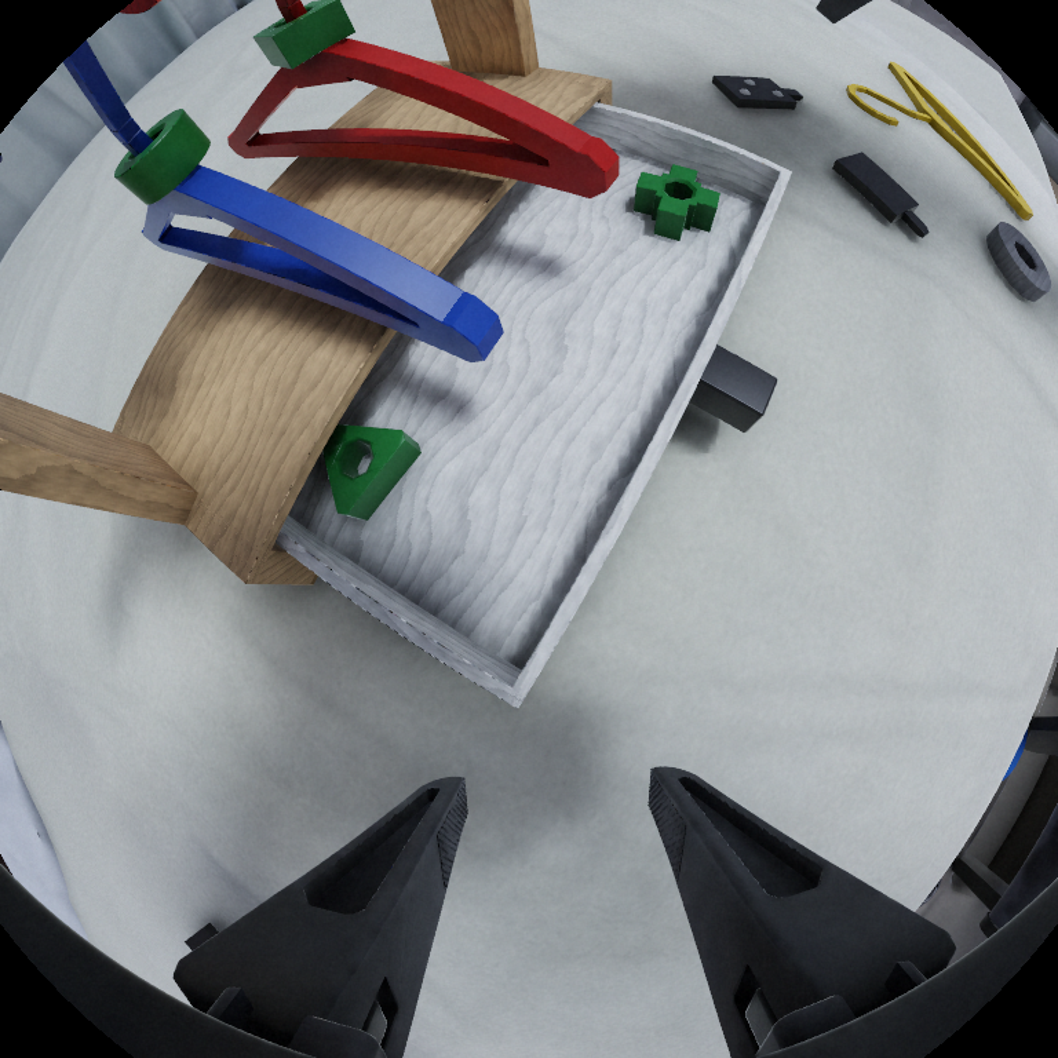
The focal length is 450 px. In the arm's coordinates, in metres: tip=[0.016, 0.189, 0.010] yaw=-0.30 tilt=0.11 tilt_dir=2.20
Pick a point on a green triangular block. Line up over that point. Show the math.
Green triangular block: pixel (391, 452)
Going straight down, the gripper lands at: (567, 723)
Offset right in the image: about -0.046 m
Offset up in the image: about 0.085 m
Image right, in the arm's axes = (cos(yaw), sin(yaw)) = (cos(-0.30), sin(-0.30)) = (0.955, -0.296)
Image up, in the arm's axes = (-sin(yaw), cos(yaw)) = (0.296, 0.955)
Move = offset right * image right + offset up * image up = -0.046 * (0.955, -0.296) + 0.085 * (0.296, 0.955) = (-0.019, 0.095) m
Goal = tip + move = (0.016, 0.189) + (-0.019, 0.095) = (-0.003, 0.284) m
Length of the move = sqrt((-0.019)^2 + 0.095^2) = 0.097 m
Already lined up (within 0.02 m)? 0.097 >= 0.02, so no
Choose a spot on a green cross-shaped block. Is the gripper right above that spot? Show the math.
Green cross-shaped block: pixel (692, 201)
Going straight down, the gripper lands at: (567, 723)
Offset right in the image: about 0.053 m
Offset up in the image: about 0.173 m
Image right, in the arm's axes = (cos(yaw), sin(yaw)) = (cos(-0.30), sin(-0.30)) = (0.955, -0.296)
Image up, in the arm's axes = (-sin(yaw), cos(yaw)) = (0.296, 0.955)
Move = offset right * image right + offset up * image up = 0.053 * (0.955, -0.296) + 0.173 * (0.296, 0.955) = (0.102, 0.150) m
Goal = tip + move = (0.016, 0.189) + (0.102, 0.150) = (0.118, 0.339) m
Length of the move = sqrt(0.102^2 + 0.150^2) = 0.181 m
Lined up (within 0.02 m)? 0.181 >= 0.02, so no
